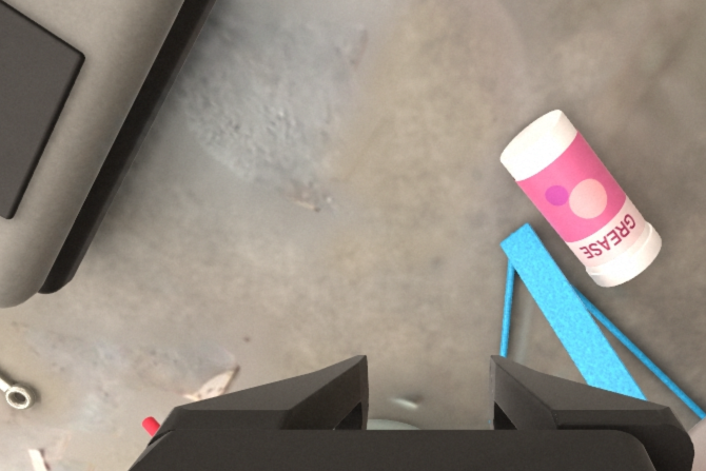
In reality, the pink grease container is 3.6 inches wide.
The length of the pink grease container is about 8.9 inches.
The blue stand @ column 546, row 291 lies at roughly 32.8 inches from the camera.
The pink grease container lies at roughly 30.6 inches from the camera.
